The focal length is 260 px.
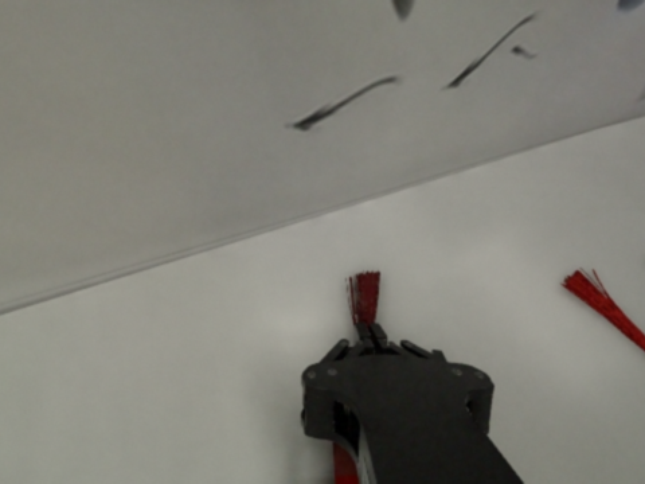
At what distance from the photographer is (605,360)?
0.186 m

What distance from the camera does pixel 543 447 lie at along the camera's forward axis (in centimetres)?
15.8

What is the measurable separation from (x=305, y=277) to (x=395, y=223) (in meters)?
0.102

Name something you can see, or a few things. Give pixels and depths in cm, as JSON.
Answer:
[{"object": "red bookmark", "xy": [364, 307], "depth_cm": 19.5}]

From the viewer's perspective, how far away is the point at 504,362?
184mm

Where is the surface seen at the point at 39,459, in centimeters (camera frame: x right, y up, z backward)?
(-16.4, -12.7, -15.1)

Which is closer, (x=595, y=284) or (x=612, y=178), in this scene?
(x=595, y=284)

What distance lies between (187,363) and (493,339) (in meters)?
0.221

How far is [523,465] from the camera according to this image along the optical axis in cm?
15.3

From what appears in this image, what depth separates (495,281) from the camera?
0.716ft

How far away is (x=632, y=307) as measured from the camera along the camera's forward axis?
0.684 feet

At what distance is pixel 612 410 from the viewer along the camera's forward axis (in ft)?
0.555

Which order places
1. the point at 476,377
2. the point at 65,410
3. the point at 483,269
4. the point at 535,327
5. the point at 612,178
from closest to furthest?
the point at 476,377 < the point at 65,410 < the point at 535,327 < the point at 483,269 < the point at 612,178

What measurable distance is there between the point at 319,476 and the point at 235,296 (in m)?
0.127

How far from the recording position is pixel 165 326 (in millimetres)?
193

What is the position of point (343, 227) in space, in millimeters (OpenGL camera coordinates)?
(19, 12, -246)

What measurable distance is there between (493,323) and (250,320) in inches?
7.30

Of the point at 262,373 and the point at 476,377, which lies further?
the point at 262,373
